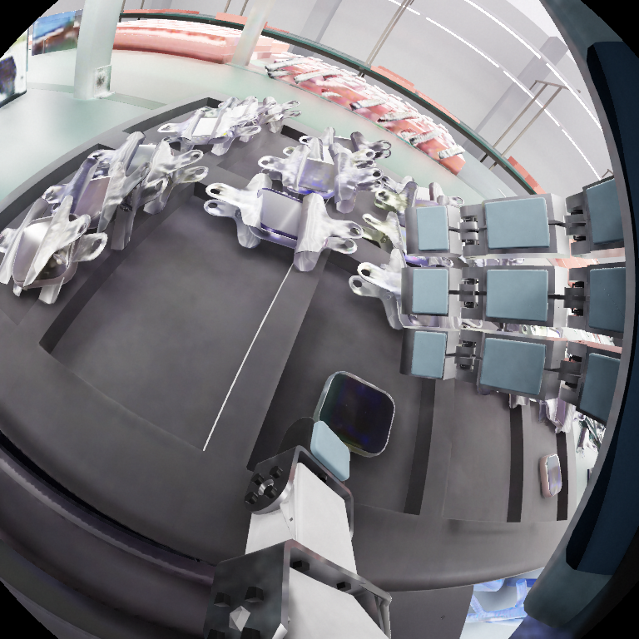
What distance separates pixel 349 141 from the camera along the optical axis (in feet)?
0.910

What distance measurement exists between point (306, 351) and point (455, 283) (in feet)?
0.290

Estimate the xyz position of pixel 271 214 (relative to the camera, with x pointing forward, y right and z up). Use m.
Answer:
(0.162, -0.029, 0.064)

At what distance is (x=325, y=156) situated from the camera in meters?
0.251

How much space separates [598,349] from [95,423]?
197 mm

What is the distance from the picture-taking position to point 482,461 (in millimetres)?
169

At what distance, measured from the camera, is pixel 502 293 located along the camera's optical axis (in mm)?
109

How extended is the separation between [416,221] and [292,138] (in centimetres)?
25.2

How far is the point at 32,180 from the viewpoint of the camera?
0.115 meters

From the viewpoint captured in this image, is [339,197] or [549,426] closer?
[339,197]

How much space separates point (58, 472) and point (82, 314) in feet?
0.265

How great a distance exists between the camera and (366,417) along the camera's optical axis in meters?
0.141

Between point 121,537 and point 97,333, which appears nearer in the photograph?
point 121,537

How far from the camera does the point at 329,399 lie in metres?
0.138

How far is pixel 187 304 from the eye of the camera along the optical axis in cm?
14.3

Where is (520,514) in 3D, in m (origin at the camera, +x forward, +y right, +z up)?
(0.142, 0.154, -0.149)

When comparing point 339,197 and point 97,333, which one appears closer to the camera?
point 97,333

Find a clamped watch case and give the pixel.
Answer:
[47, 253]

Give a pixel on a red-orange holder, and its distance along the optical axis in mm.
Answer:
(406, 135), 555 mm
